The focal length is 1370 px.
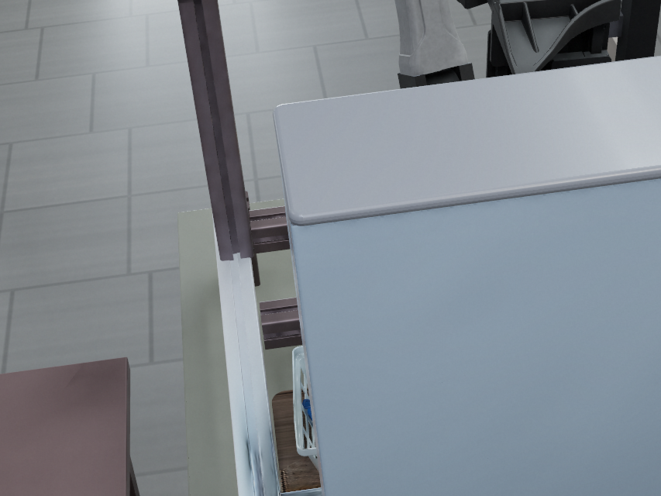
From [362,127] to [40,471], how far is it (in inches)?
30.62

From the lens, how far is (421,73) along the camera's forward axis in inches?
57.42

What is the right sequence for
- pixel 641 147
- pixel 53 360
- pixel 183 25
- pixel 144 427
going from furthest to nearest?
pixel 53 360 → pixel 144 427 → pixel 183 25 → pixel 641 147

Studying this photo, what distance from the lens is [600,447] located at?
1.067 meters

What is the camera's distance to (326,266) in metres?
0.927

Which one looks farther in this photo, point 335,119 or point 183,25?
point 183,25

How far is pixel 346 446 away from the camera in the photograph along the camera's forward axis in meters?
1.033

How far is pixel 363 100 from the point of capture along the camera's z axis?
100.2 centimetres

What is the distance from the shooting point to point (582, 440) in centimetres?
106.0

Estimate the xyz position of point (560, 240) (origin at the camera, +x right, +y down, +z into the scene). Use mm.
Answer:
(157, -5, 937)

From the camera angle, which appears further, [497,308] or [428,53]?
[428,53]

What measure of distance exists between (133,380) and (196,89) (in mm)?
1423

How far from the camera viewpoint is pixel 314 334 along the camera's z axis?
96.2 centimetres

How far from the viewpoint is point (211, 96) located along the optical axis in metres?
1.465

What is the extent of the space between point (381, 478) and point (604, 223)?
275 mm

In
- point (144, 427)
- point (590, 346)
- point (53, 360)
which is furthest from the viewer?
point (53, 360)

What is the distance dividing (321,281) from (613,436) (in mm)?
286

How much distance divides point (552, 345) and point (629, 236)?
105 mm

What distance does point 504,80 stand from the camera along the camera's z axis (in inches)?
39.66

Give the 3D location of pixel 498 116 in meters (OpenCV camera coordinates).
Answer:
(0.119, -0.093, 0.970)

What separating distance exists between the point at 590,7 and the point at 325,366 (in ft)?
1.164

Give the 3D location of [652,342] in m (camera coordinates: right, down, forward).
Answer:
(0.237, 0.070, 1.005)

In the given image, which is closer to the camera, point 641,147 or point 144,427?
point 641,147
